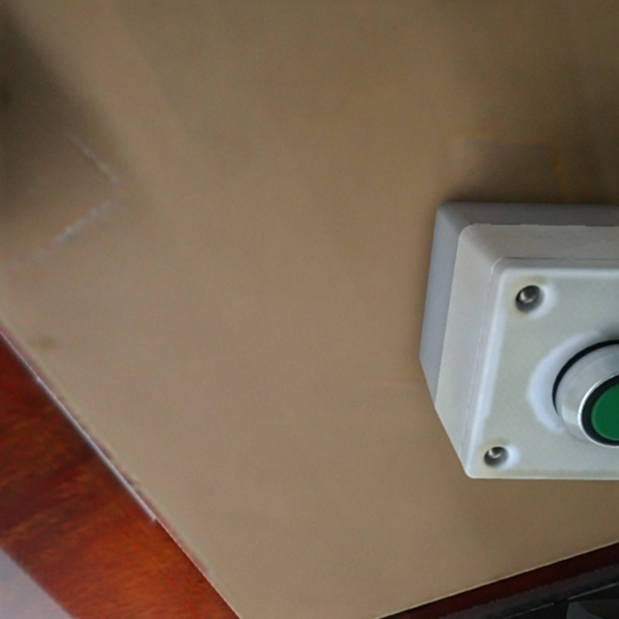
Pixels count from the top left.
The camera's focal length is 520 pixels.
I want to know how far the surface at (287, 105) is from the surface at (215, 28).
=> The distance is about 34 millimetres.
Does the surface at (319, 359) lie farther from the camera than the surface at (250, 129)? Yes or no?
=> Yes
What's the length of the vector from the surface at (250, 129) to the surface at (87, 470)?
=> roughly 192 millimetres
Find the distance between the surface at (405, 295) and the surface at (319, 359).
=> ~47 millimetres
Estimate depth: the surface at (89, 334).
=> Approximately 223 millimetres.
I want to know how far the surface at (405, 295) is from the camera.
=> Roughly 216 millimetres.
What depth does the camera see the surface at (87, 470) at?
=> Depth: 267 millimetres.
